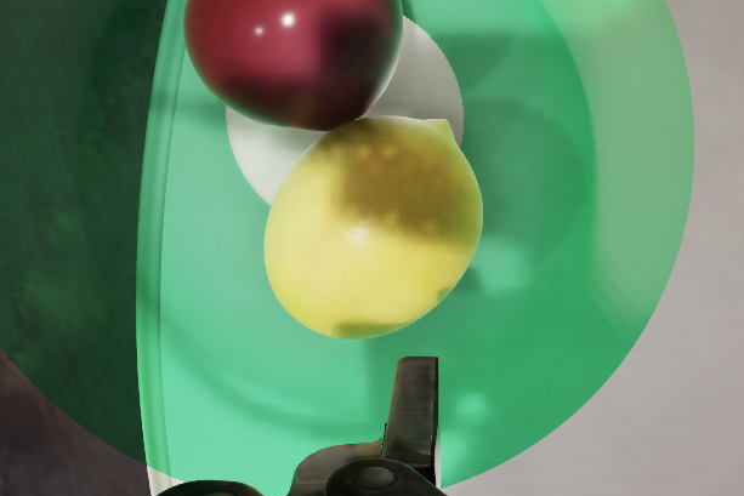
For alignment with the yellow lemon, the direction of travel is left.
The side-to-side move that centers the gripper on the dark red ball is 7 cm left.
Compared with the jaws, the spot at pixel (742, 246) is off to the right.
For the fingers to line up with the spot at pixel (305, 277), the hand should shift 7 cm left.
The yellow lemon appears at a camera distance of 22 cm.
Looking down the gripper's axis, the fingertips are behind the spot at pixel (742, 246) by 12 cm.
